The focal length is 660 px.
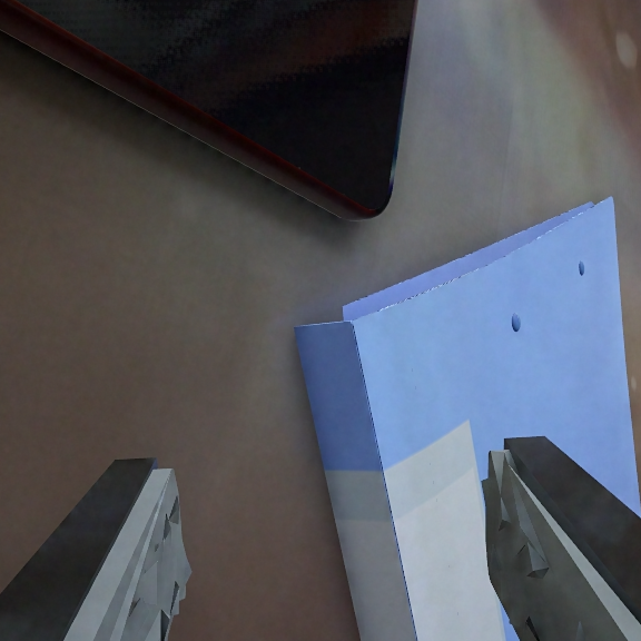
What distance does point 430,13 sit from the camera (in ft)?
0.764

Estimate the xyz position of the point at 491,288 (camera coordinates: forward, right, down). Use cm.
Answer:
(21.3, 5.5, -1.0)

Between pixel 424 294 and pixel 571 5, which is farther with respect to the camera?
pixel 571 5

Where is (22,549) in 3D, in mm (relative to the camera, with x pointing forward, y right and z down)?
(125, -56, 43)

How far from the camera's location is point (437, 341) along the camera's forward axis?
191 mm

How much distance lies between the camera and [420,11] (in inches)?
8.98

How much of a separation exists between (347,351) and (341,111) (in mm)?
65

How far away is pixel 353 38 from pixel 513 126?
121 mm

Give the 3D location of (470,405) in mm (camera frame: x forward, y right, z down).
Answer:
(203, 46, 26)

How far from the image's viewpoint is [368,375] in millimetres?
175

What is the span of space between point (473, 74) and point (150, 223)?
16.4 cm

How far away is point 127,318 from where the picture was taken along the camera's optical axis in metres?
0.142

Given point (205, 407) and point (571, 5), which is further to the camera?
point (571, 5)

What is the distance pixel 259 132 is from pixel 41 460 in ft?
0.285

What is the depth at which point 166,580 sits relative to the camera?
6.2cm

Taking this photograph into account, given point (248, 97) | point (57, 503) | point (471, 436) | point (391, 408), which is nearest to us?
point (57, 503)

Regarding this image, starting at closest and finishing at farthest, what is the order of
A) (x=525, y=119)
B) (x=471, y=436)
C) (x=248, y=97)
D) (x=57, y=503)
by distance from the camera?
(x=57, y=503), (x=248, y=97), (x=471, y=436), (x=525, y=119)

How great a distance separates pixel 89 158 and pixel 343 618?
14.4cm

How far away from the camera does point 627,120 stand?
0.391m

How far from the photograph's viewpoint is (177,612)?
0.205 ft

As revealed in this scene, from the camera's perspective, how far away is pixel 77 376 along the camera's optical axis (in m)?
0.133

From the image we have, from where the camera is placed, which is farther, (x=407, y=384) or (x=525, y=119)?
(x=525, y=119)

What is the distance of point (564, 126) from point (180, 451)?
0.851 ft
